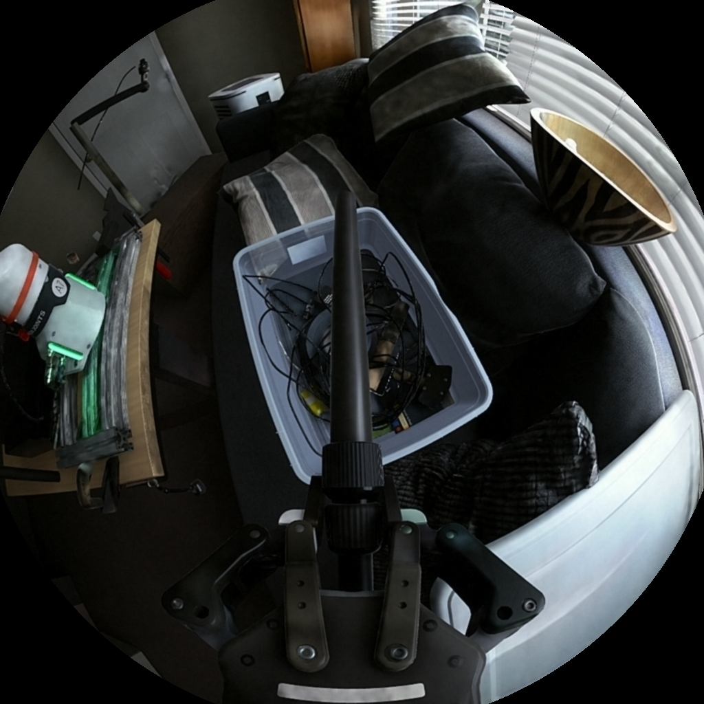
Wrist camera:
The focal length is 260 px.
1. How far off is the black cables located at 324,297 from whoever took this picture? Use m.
around 0.639 metres
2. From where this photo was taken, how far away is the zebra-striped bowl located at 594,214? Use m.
around 0.212 metres
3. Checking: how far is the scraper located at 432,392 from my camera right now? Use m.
around 0.532 metres
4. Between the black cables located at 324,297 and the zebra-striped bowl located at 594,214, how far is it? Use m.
around 0.593 metres
